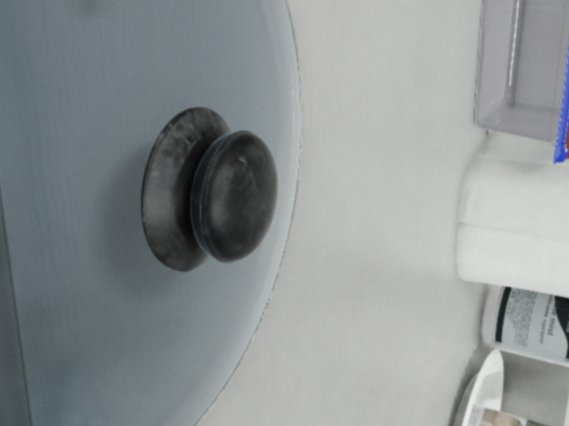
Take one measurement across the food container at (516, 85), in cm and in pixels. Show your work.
Real size: about 8.0 cm
Edge pixels: (477, 48), (567, 60)
Size in pixels = sqrt((567 - 477)^2 + (60 - 48)^2) = 91 px
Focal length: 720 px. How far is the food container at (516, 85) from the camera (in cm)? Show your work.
Depth = focal length * real size / size in pixels = 720 * 8.0 / 91 = 63.3 cm
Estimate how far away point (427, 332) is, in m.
0.684
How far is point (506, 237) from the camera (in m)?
0.687
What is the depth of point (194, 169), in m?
0.244
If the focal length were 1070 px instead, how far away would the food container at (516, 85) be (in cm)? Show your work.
Depth = focal length * real size / size in pixels = 1070 * 8.0 / 91 = 94.1 cm
